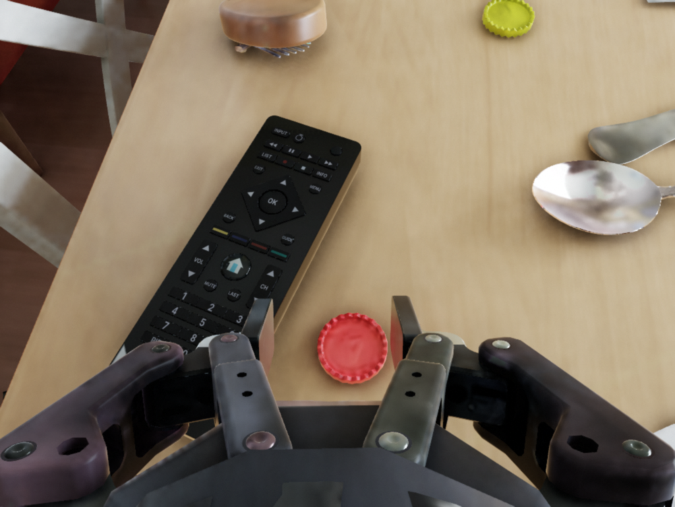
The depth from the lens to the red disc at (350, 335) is 10 inches.
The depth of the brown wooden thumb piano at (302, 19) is 12 inches.
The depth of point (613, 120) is 12 inches.
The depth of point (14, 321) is 42 inches.
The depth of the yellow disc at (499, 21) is 13 inches.
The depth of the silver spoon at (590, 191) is 11 inches.
